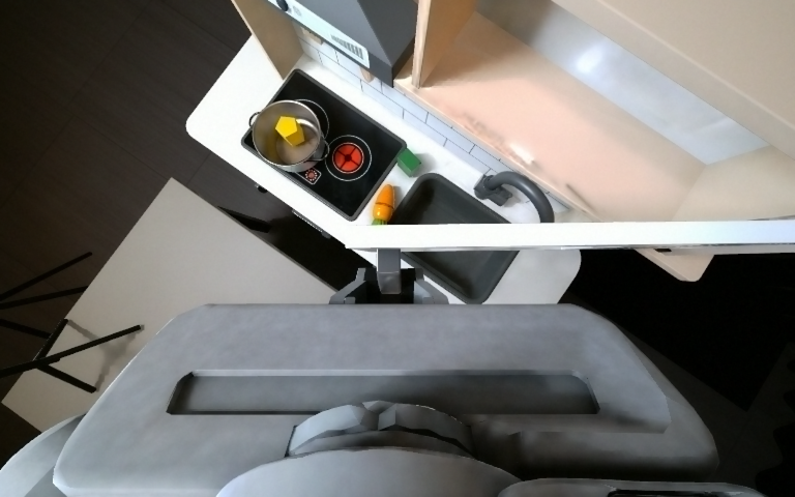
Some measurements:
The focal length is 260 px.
**Compare the green block at pixel [405, 162] and the yellow block at pixel [294, 139]: which is nearer the fingertips?**
the green block

**Give the two-axis move, ignoring depth, that centers the gripper on the pot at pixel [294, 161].**
19.6 centimetres left, then 1.0 centimetres up

**For this image, determine the depth of the faucet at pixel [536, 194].**
37.3 centimetres

**can u tell if the faucet is left or right of gripper**
right

